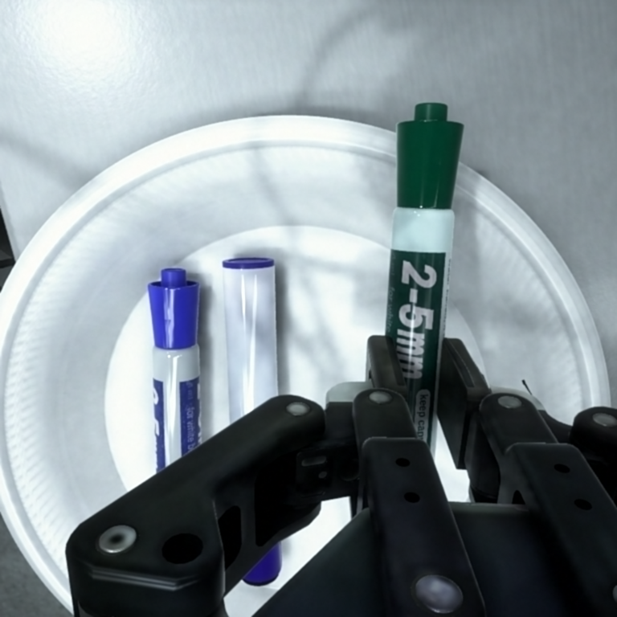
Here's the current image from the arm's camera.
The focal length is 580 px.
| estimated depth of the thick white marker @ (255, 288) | 20.2cm |
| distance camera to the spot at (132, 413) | 23.2cm |
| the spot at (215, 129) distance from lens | 18.2cm |
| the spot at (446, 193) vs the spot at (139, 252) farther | the spot at (139, 252) |
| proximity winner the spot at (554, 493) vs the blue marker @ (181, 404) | the spot at (554, 493) |
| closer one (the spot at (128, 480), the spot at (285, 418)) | the spot at (285, 418) |
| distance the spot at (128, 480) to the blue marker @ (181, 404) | 5.2cm |
